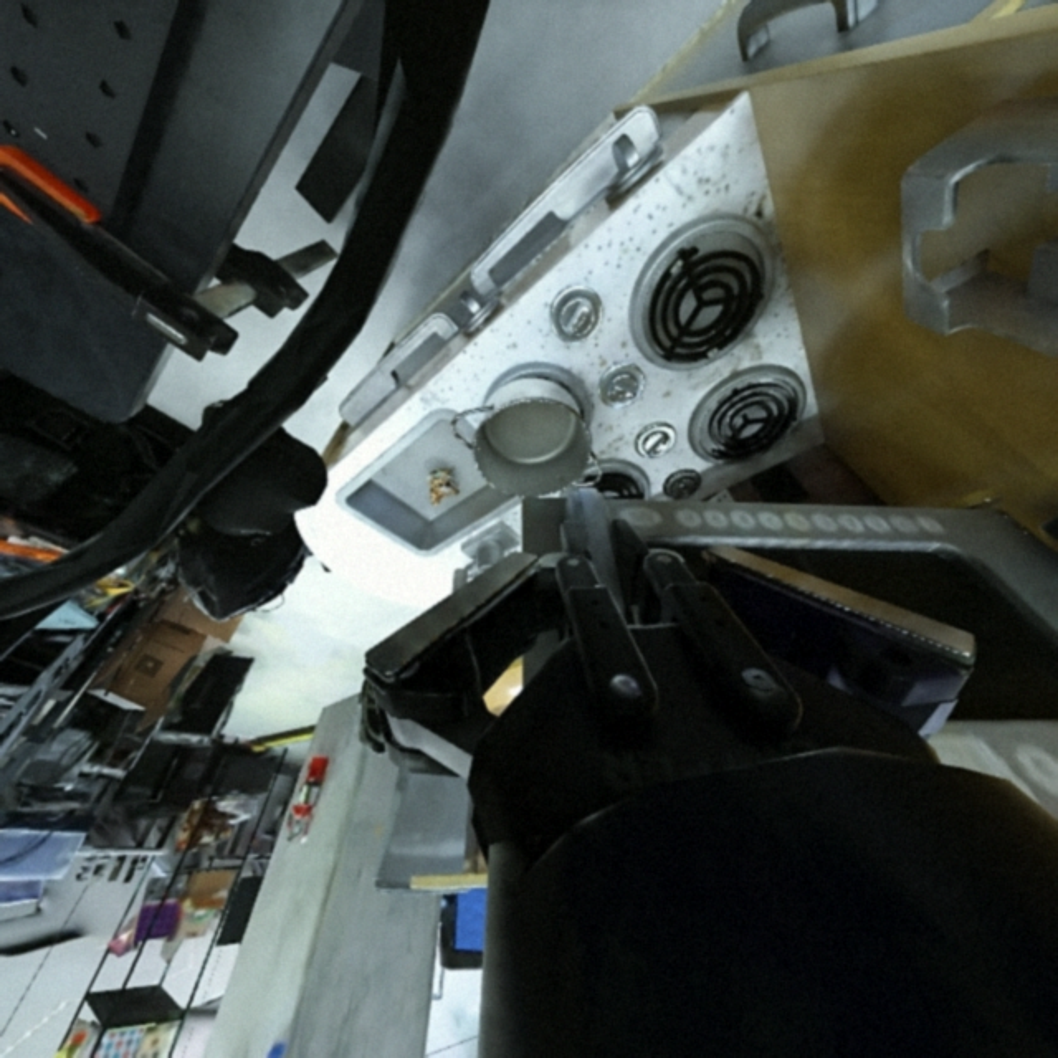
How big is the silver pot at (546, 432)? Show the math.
True span ≈ 13.4 cm
Edges: (496, 390), (560, 490)
Span in pixels = √((560 − 496)² + (490 − 390)²) = 119 px
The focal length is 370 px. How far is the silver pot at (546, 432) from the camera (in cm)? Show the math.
Distance from the camera = focal length × true span / span in pixels = 370 × 13.4 / 119 = 41.7 cm
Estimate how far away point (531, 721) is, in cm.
7.0
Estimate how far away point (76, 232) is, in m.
0.194
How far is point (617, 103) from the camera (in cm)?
64.8
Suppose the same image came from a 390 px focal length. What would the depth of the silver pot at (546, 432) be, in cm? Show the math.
Distance from the camera = focal length × true span / span in pixels = 390 × 13.4 / 119 = 43.9 cm
